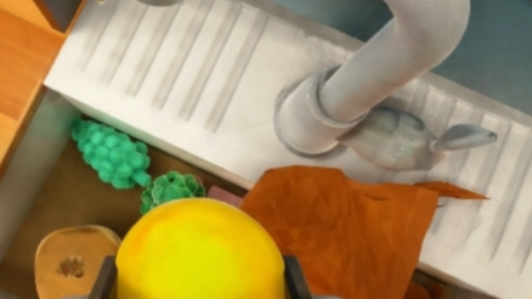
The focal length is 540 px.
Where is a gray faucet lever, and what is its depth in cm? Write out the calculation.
Location: (412, 147)
Opposite edges: (408, 171), (420, 118)
Apparent span = sqrt((420 - 408)^2 + (171 - 118)^2) = 54 px
True span: about 2.8 cm
Distance = focal length * true span / apparent span = 540 * 2.8 / 54 = 28.0 cm
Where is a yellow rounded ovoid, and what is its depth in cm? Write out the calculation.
Location: (204, 271)
Opposite edges: (117, 286), (284, 286)
Apparent span = 284 - 117 = 167 px
True span: about 5.6 cm
Distance = focal length * true span / apparent span = 540 * 5.6 / 167 = 18.1 cm
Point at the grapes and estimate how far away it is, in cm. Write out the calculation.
Location: (105, 151)
Opposite edges: (99, 176), (120, 133)
Apparent span = sqrt((120 - 99)^2 + (176 - 133)^2) = 48 px
True span: about 3.6 cm
Distance = focal length * true span / apparent span = 540 * 3.6 / 48 = 40.5 cm
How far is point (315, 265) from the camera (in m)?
0.286
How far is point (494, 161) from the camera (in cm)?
33.1
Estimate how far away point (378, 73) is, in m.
0.185
